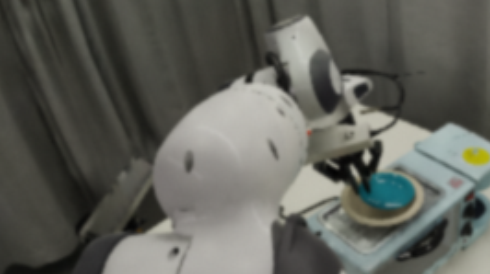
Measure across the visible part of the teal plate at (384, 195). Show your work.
Physical size ≈ 10.3 cm
Opposite edges: (359, 191), (414, 191)
Size in the image = 414 - 359 = 55 px
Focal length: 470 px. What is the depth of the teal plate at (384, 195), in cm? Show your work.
Depth = focal length · physical size / size in the image = 470 · 10.3 / 55 = 88.0 cm
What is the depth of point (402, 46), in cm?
162.9
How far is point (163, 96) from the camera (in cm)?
256.6
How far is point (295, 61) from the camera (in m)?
0.625
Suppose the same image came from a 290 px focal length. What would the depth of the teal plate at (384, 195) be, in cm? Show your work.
Depth = focal length · physical size / size in the image = 290 · 10.3 / 55 = 54.3 cm
